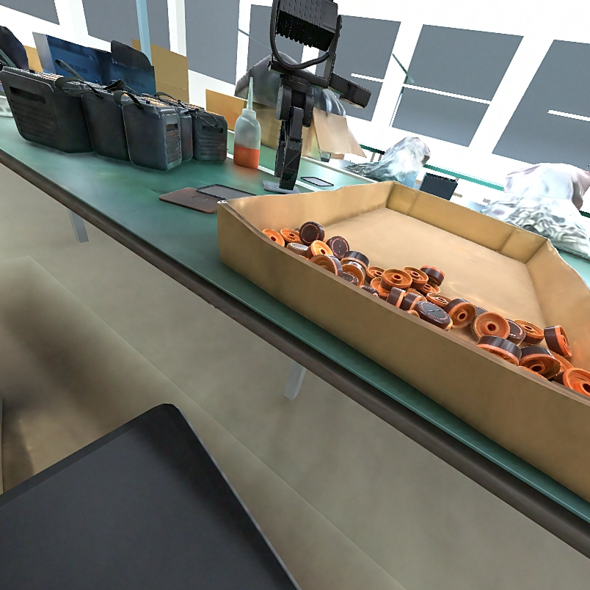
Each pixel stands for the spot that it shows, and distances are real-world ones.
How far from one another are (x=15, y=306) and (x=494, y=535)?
1.822m

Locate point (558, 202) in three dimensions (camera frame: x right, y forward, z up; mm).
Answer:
(809, 662, 283)

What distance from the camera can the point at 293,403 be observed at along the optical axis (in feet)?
3.066

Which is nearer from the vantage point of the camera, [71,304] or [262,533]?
[262,533]

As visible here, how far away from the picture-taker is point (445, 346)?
0.423 feet

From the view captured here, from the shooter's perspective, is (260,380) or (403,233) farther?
(260,380)

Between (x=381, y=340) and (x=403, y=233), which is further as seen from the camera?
(x=403, y=233)

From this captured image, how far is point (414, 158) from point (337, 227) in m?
0.757

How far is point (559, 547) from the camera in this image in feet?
2.262

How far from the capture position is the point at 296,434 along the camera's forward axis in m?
0.848

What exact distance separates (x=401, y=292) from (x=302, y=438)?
799 millimetres

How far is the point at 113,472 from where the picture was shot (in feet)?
1.658

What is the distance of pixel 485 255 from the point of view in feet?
1.344

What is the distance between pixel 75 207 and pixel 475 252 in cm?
58.8

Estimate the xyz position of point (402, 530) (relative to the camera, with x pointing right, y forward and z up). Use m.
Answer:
(0.306, 0.684, -0.640)

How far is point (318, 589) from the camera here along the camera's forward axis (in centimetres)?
58.9

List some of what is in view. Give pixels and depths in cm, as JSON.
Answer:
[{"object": "dark grey box", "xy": [111, 115], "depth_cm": 39.1}]

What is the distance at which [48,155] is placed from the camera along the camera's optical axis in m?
0.390
